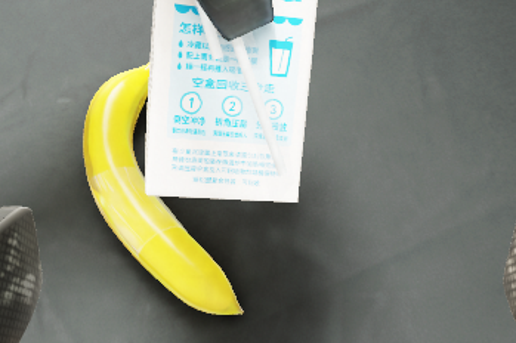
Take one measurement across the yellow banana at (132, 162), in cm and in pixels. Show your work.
True size ~ 15.6 cm
Endpoints: (103, 84), (187, 304)
Apparent size = sqrt((187 - 103)**2 + (304 - 84)**2) = 235 px
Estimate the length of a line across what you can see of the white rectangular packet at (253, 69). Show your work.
True size ~ 6.4 cm
Endpoints: (149, 64), (310, 72)
Apparent size = sqrt((310 - 149)**2 + (72 - 64)**2) = 161 px
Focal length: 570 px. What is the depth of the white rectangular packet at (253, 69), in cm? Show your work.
Depth = focal length * true size / apparent size = 570 * 6.4 / 161 = 22.7 cm
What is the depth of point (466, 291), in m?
0.357
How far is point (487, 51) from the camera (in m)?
0.443
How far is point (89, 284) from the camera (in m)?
0.362
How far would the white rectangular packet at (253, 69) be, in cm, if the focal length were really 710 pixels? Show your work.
Depth = focal length * true size / apparent size = 710 * 6.4 / 161 = 28.2 cm
